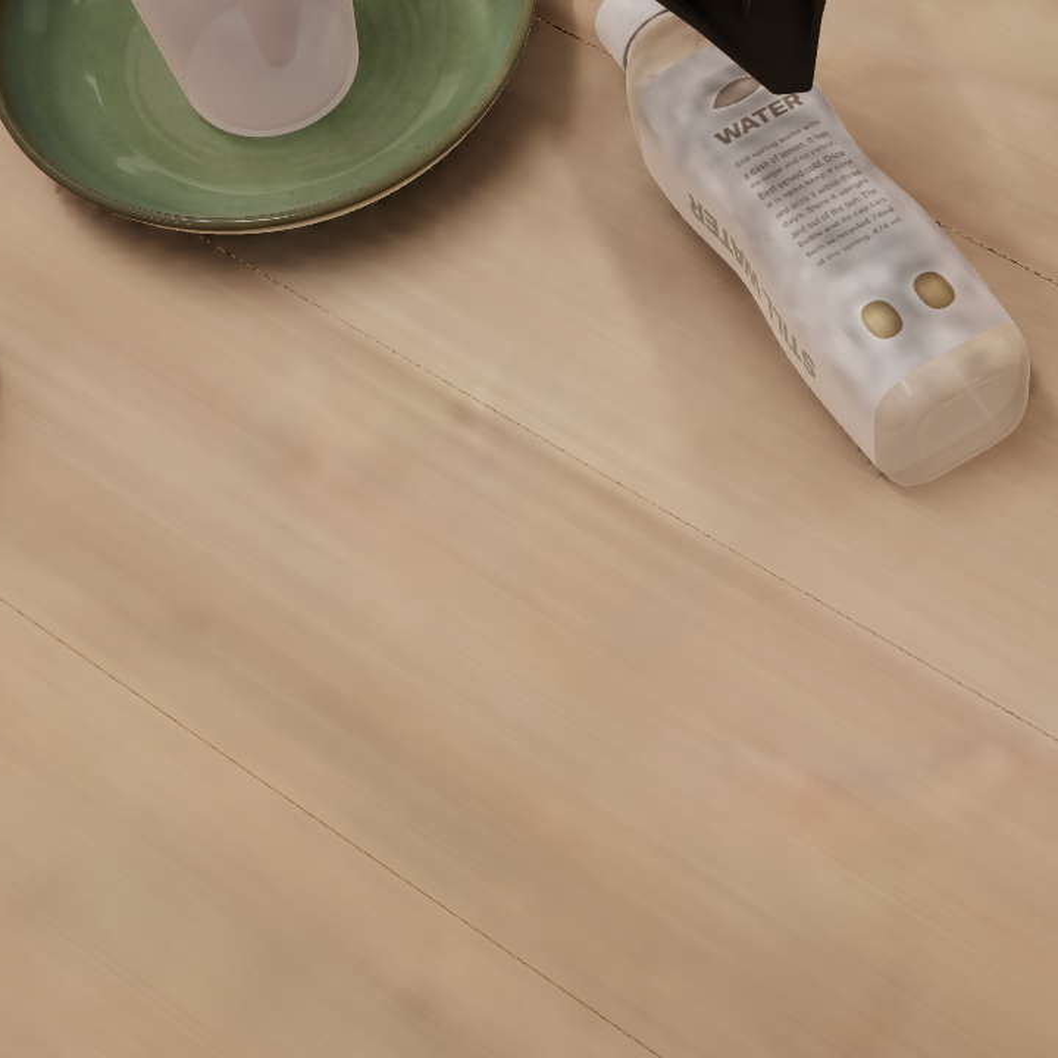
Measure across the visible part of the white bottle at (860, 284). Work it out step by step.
Real size ≈ 19.1 cm
Edge pixels: (658, 16), (984, 450)
Apparent size = √((984 - 658)² + (450 - 16)²) = 543 px
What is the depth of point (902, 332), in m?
0.79
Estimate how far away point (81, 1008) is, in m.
0.76
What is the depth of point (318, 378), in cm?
86.9
